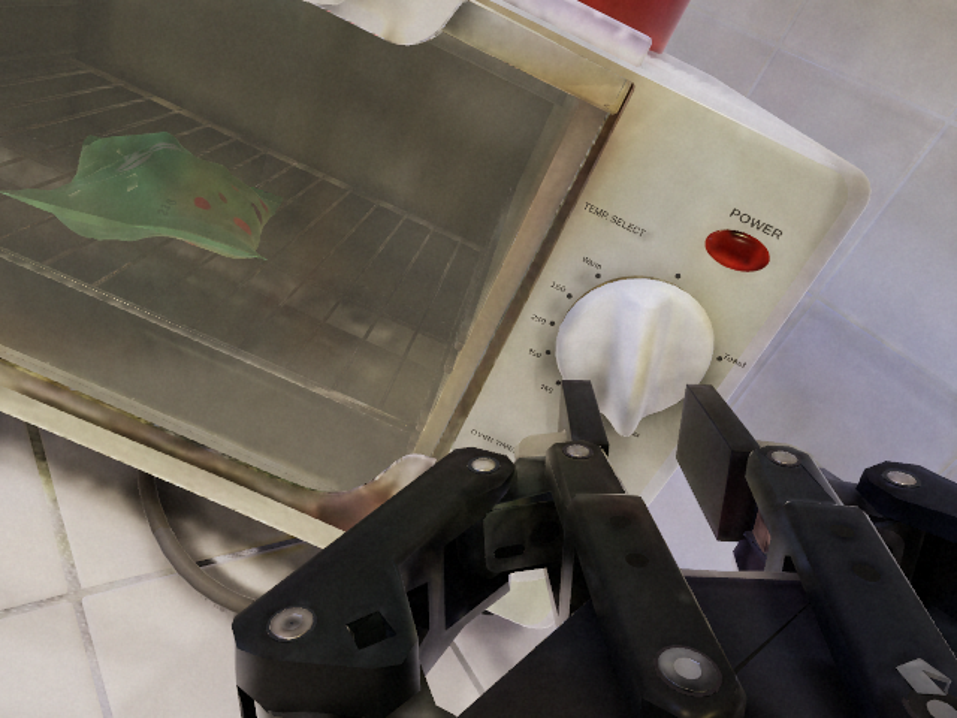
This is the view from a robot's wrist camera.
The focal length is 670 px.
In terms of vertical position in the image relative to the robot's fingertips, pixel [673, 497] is further down.
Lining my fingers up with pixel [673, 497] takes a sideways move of 64 millimeters to the right.
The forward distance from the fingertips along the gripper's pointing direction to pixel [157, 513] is 39 millimeters.
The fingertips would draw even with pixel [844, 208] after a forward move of 8 millimeters.
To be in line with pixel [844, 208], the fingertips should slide 47 millimeters to the right.
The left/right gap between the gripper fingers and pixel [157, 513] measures 156 millimeters to the left.
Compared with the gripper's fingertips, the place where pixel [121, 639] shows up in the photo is lower.
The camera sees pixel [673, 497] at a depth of 391 millimeters.
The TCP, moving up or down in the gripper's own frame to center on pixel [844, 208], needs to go 52 millimeters up.
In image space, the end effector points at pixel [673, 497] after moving down.
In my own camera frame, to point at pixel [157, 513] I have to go down.
